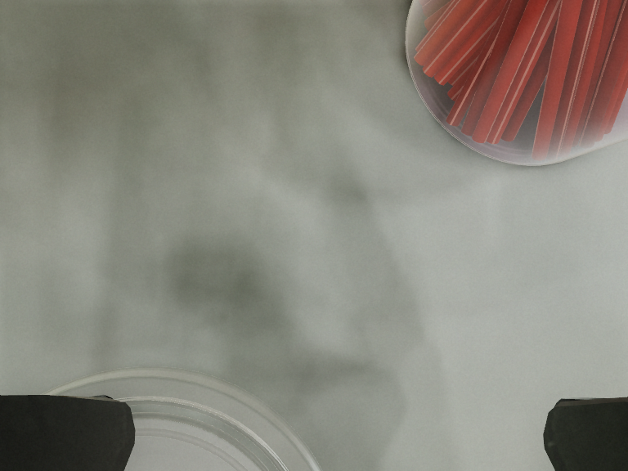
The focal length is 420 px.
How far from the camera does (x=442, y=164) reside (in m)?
0.139

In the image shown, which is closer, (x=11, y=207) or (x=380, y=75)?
(x=11, y=207)

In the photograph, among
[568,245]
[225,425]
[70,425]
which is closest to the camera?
[70,425]

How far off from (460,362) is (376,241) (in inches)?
1.80

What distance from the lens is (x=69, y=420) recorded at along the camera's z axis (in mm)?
66

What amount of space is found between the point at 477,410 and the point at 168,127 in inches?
5.11

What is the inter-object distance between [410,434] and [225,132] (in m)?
0.108

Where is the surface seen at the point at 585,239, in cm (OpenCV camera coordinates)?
(9.2, 0.2, 14.2)

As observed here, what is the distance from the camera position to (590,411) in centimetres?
7.2

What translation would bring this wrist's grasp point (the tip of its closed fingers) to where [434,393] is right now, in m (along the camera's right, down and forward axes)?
(0.033, 0.017, 0.044)

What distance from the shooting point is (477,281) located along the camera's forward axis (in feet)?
0.442

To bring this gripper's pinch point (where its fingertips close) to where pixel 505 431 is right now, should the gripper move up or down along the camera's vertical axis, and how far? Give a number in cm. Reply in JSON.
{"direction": "down", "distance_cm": 2.9}

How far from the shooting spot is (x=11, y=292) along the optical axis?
0.386ft

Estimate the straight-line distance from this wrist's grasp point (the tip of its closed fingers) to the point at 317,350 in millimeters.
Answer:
42

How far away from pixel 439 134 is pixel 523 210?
38 mm

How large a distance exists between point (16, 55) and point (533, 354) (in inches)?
7.31

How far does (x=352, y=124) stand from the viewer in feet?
0.451

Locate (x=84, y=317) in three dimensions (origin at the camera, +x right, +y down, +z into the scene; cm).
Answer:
(-6.5, 2.3, 11.9)

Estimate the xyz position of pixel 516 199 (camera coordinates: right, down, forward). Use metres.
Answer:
(0.068, -0.012, 0.141)

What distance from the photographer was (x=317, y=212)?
0.432ft

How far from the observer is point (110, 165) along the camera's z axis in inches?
4.96

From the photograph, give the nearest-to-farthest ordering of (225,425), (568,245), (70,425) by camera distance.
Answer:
(70,425)
(225,425)
(568,245)

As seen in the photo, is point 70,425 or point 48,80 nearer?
point 70,425

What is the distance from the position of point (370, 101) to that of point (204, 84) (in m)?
0.054

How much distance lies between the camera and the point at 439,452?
12.6 centimetres

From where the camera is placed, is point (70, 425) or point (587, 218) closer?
point (70, 425)

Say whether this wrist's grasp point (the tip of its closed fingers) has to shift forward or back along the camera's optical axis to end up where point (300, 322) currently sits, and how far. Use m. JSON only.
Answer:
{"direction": "forward", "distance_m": 0.042}
